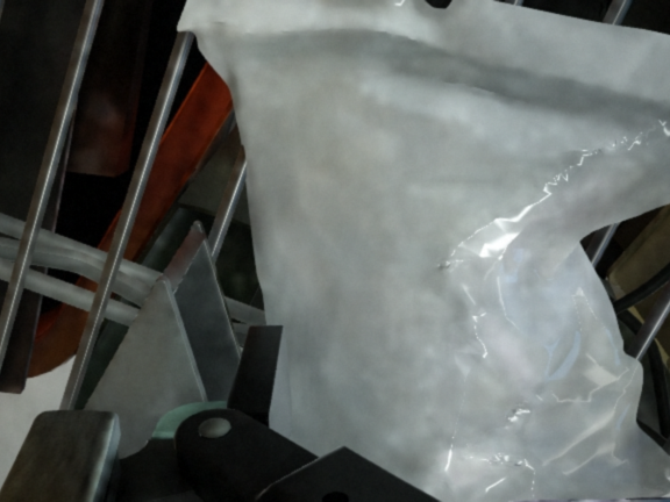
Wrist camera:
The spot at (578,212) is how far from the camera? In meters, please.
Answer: 0.140 m.
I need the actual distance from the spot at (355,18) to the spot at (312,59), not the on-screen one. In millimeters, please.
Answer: 14 mm.
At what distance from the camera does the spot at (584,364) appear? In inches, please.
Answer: 6.2 in.
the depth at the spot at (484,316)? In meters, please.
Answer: 0.144 m.
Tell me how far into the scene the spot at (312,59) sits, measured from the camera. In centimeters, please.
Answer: 15.3 cm.
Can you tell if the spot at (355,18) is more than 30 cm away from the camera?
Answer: No.
